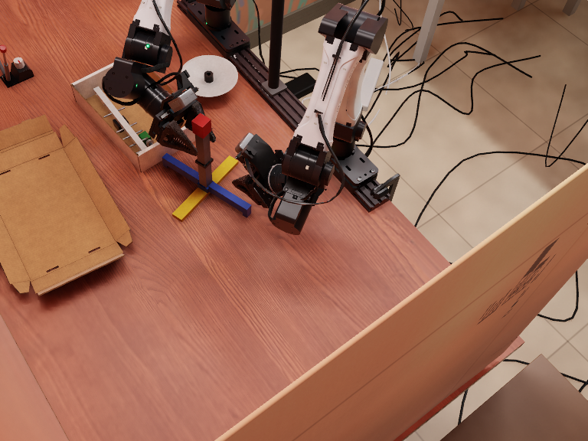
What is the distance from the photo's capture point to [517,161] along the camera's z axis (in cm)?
249.1

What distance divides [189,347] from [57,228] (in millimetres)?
386

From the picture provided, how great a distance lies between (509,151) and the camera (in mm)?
2505

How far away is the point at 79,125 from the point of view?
149.4 cm

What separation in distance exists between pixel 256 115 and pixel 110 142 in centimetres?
34.4

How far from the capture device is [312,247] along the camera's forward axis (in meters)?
1.36

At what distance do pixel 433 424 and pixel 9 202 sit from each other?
1319 millimetres

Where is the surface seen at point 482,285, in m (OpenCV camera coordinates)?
(0.155, 0.053, 0.533)

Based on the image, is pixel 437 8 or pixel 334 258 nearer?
pixel 334 258

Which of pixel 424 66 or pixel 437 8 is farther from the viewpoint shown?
pixel 424 66

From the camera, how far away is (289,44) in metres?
2.76

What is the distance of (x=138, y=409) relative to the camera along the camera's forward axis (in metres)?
1.15

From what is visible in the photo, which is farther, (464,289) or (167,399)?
(167,399)

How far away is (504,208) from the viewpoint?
7.759ft

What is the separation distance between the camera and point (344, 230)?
1.39m

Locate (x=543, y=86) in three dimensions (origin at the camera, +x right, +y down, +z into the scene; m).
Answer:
(1.052, -0.562, 2.726)

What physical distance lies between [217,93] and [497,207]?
1278mm
